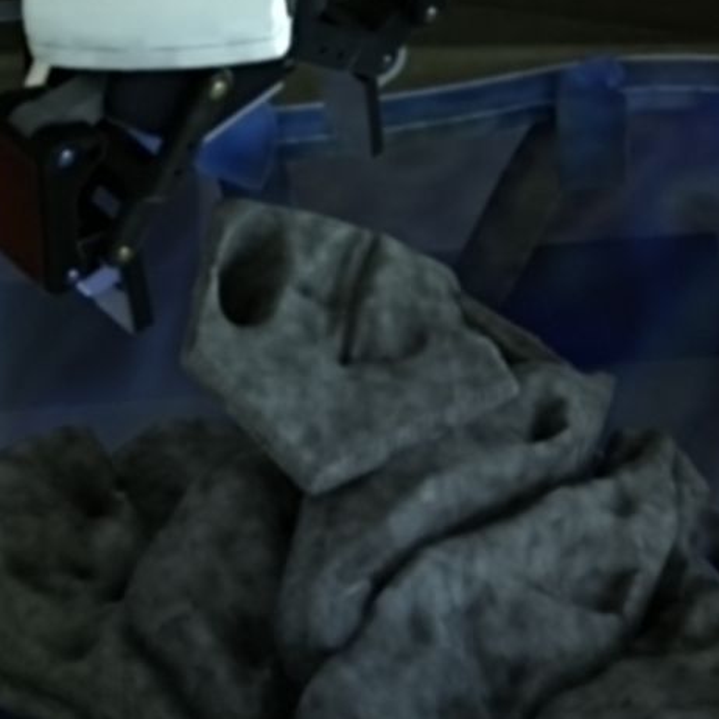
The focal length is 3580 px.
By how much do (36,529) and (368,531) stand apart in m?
0.118

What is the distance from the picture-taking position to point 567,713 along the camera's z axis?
1.046 meters

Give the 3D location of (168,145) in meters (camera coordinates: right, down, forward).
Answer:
(-0.053, -0.059, 0.989)

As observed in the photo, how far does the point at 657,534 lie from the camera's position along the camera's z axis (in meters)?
1.104

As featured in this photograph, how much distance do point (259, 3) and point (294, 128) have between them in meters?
0.327

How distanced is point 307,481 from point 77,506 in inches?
4.19

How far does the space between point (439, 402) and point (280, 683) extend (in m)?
0.097

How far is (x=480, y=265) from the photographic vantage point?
127.9 centimetres

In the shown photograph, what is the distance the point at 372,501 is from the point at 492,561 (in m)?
0.040

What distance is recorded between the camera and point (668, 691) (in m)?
1.051

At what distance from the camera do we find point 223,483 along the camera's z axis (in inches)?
43.16

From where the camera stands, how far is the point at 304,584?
106.0 cm

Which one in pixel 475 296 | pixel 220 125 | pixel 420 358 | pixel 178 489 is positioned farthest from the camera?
pixel 475 296

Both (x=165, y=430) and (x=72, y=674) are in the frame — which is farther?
(x=165, y=430)

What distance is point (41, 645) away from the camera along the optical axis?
1.103 m

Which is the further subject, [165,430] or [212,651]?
[165,430]

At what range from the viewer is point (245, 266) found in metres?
1.106

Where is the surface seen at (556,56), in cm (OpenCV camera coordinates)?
(11.2, -17.3, 204.3)

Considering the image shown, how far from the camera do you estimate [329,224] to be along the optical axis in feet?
3.604

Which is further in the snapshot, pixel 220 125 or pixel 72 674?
pixel 72 674

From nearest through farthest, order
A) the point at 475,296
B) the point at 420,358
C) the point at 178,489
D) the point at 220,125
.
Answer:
the point at 220,125 < the point at 420,358 < the point at 178,489 < the point at 475,296

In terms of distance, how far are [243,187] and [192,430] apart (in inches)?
3.62

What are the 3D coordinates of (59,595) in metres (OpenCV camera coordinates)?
(-0.093, 0.073, 1.111)
